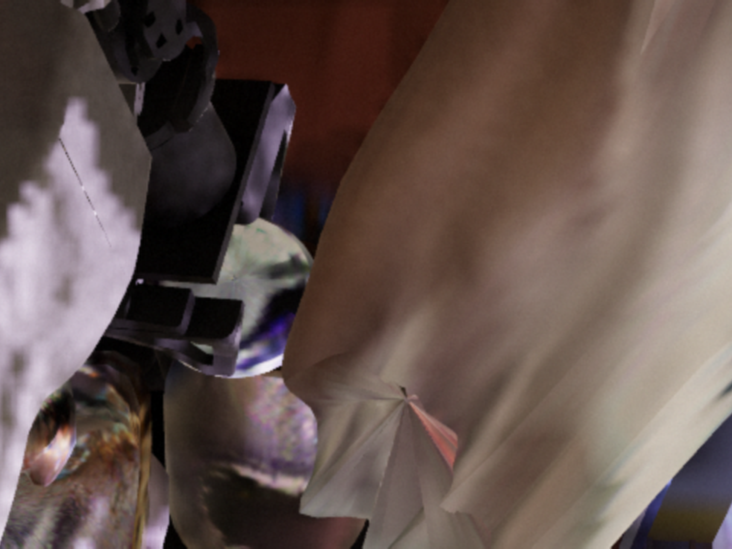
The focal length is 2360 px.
Input: What distance is the spot at pixel column 49, row 147 from the camera at?
1) 82.6 cm
2) 332.3 cm
3) 165.7 cm
Output: 1
Input: What's the camera depth reading for the spot at pixel column 6, row 438?
1) 80.3 cm
2) 144.5 cm
3) 24.8 cm
4) 44.6 cm
Output: 1
Input: What distance separates the spot at pixel column 267, row 163 from the spot at pixel column 327, row 101?
1) 16.3 cm
2) 54.6 cm
3) 24.4 cm
4) 36.5 cm
Output: 3
Input: Which one is more distant from the lens: the spot at pixel column 327, row 101 or the spot at pixel column 269, row 133?
1) the spot at pixel column 269, row 133
2) the spot at pixel column 327, row 101
Output: 2
Input: Looking at this photo, what's the depth of the spot at pixel column 321, row 150?
1) 66.8 cm
2) 133.1 cm
3) 33.6 cm
Output: 2
